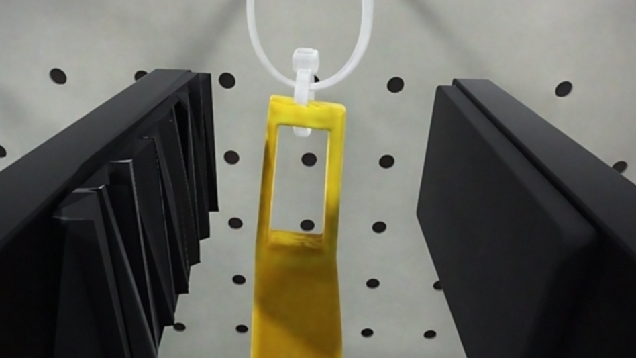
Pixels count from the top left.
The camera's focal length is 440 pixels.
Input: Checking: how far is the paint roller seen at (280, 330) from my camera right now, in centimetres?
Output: 9.2 cm
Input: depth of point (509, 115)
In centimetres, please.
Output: 6.0 cm
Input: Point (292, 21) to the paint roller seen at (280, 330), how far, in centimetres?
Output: 9.6 cm
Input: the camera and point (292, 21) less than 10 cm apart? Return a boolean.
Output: false
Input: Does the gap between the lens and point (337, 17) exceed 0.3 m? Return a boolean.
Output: false
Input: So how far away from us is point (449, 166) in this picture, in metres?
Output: 0.068 m
